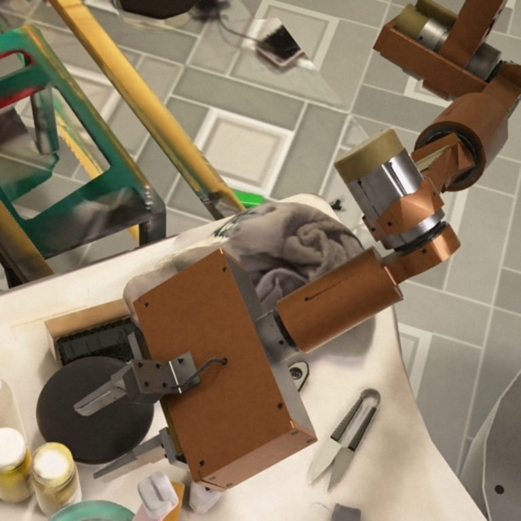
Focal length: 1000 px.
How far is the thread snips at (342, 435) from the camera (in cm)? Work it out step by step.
Real size ~ 2.4 cm
Edges: (334, 431), (358, 444)
Apparent size = sqrt((358 - 334)**2 + (444 - 431)**2) = 27 px
Depth = focal length * real size / apparent size = 1000 * 2.4 / 27 = 88.9 cm
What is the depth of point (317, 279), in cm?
71.3
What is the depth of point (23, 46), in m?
1.722
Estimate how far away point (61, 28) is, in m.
2.190
